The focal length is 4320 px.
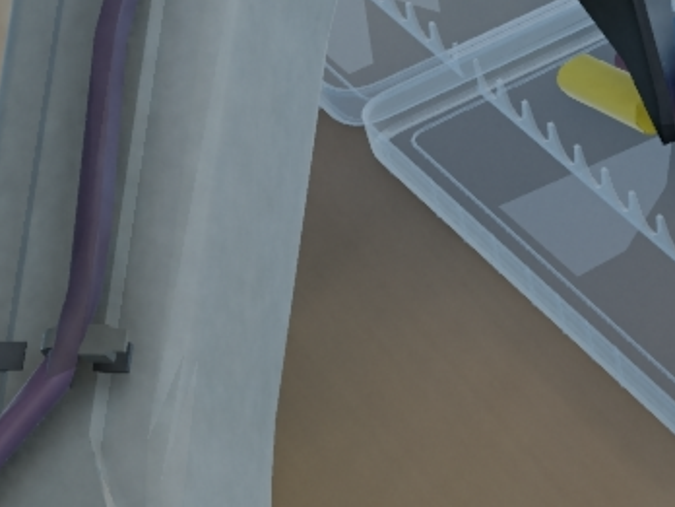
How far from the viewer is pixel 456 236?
1.132m

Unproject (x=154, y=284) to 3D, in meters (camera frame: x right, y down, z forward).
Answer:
(-0.032, 0.005, 0.749)

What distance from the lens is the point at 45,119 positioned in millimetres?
766

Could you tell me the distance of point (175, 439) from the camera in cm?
74.2

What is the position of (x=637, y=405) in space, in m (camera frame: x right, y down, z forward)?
(0.073, 0.037, 1.054)

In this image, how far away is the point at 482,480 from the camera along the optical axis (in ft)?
3.420

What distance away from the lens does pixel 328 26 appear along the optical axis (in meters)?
0.804

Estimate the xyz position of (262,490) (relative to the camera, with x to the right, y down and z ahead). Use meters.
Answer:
(-0.013, 0.042, 0.772)

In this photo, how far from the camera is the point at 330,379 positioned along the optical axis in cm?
109.1

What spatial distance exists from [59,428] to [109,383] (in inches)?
0.46

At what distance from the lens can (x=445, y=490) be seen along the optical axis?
1.043m

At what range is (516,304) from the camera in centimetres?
110.0

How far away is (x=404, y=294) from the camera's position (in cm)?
111.5
